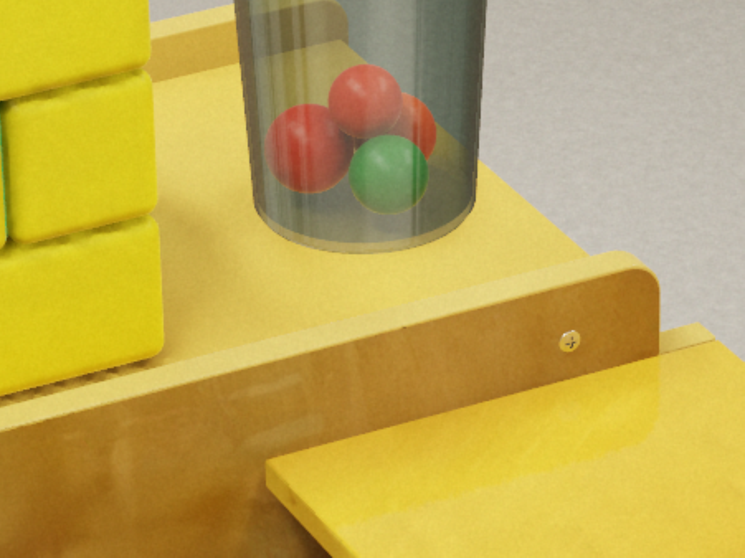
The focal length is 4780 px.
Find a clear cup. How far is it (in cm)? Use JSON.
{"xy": [359, 85], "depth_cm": 173.0}
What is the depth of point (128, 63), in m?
1.647
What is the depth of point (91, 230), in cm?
167.5
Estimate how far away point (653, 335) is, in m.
1.730
